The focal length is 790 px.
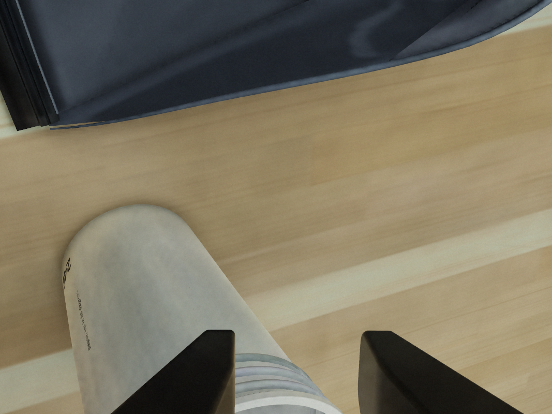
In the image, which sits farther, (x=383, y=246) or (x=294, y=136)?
(x=383, y=246)

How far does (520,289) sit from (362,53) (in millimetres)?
234

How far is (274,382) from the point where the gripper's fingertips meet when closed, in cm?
11.3

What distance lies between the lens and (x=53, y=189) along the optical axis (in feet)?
0.93

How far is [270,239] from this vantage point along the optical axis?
1.122ft

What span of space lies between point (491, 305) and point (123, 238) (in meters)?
0.23

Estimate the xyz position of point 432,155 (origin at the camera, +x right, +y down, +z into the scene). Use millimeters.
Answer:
(69, -23, 354)

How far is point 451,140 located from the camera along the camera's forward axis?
0.35 m

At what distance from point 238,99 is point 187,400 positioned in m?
0.22

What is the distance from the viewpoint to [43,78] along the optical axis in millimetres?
253

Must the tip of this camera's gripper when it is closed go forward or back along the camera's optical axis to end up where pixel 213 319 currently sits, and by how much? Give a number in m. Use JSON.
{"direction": "forward", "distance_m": 0.133}

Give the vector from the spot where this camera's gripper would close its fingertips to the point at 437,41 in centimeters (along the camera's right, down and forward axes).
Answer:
(4.6, -7.2, 12.8)

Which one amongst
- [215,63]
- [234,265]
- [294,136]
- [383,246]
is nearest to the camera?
[215,63]

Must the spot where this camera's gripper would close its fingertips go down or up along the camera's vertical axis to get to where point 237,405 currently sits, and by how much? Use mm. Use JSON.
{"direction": "down", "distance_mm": 30}

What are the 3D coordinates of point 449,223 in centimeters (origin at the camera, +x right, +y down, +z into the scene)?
(8.4, 0.8, 38.4)

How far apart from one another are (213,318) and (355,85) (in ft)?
0.39

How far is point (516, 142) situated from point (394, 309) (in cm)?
10.2

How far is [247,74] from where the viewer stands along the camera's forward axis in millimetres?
254

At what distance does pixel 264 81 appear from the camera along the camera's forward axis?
24.9 cm

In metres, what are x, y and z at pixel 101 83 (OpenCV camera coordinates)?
(-0.059, -0.042, 0.266)

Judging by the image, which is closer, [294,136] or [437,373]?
[437,373]

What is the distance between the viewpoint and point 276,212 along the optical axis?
335 millimetres

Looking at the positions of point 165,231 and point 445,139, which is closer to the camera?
point 165,231

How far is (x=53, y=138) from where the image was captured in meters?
0.27

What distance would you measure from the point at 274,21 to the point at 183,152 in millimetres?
60

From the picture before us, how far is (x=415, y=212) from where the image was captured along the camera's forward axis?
0.37m

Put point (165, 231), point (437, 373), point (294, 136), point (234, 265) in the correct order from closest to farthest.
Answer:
1. point (437, 373)
2. point (165, 231)
3. point (294, 136)
4. point (234, 265)
